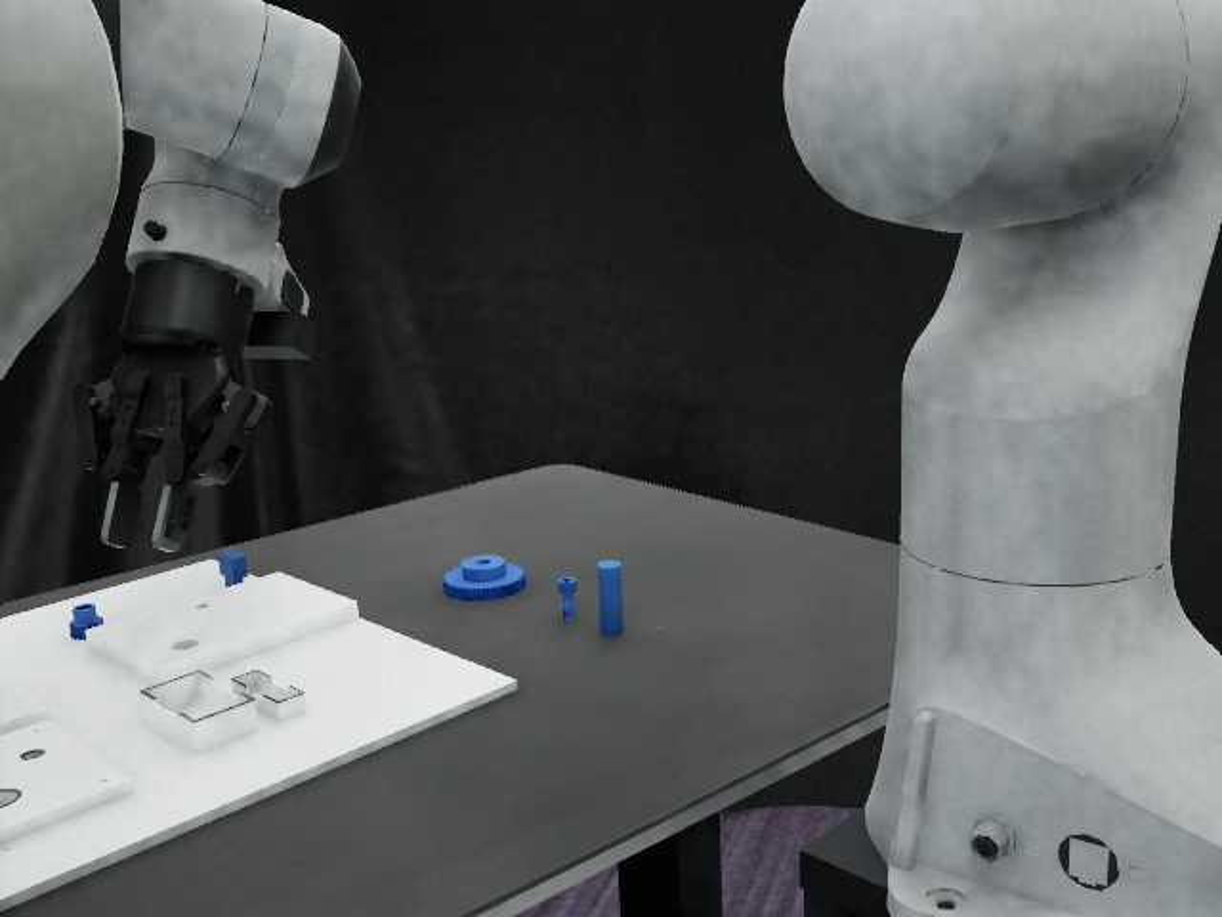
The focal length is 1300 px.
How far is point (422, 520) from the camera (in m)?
1.171
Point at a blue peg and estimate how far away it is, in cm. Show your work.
Position in the image: (608, 602)
Opposite edges: (608, 560), (612, 637)
Span in pixels = √((612 - 608)² + (637 - 560)²) = 77 px
Actual span ≈ 5.3 cm
Depth = focal length × actual span / span in pixels = 1300 × 5.3 / 77 = 89.5 cm
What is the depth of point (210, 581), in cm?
101.6
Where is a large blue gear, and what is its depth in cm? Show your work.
Position in the image: (503, 581)
Opposite edges: (442, 578), (525, 578)
Span in pixels = 525 - 442 = 83 px
Actual span ≈ 6.3 cm
Depth = focal length × actual span / span in pixels = 1300 × 6.3 / 83 = 98.7 cm
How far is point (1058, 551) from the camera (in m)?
0.507
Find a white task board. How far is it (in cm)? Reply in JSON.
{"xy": [306, 679], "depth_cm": 82.2}
